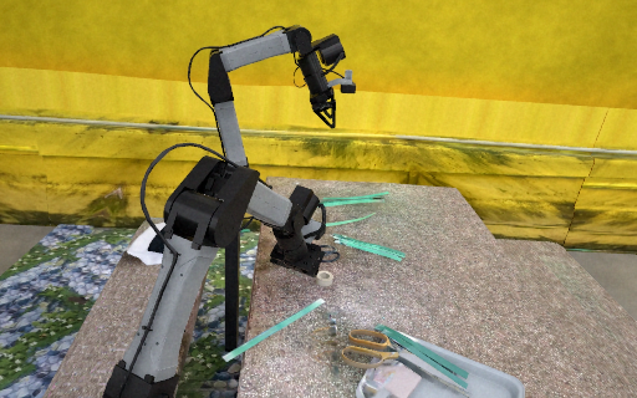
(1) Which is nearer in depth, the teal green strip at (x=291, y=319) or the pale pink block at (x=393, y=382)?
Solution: The pale pink block
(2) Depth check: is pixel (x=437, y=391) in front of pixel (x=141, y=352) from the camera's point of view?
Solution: No
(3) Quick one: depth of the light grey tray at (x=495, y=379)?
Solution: Around 866 mm
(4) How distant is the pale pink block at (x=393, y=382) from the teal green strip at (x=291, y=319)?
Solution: Around 259 mm
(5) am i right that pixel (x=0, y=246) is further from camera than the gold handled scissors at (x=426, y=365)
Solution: Yes
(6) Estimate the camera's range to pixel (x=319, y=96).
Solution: Around 1207 mm
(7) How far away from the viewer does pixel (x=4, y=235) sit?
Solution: Around 2288 mm
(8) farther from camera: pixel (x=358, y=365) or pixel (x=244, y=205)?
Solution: Pixel (x=358, y=365)
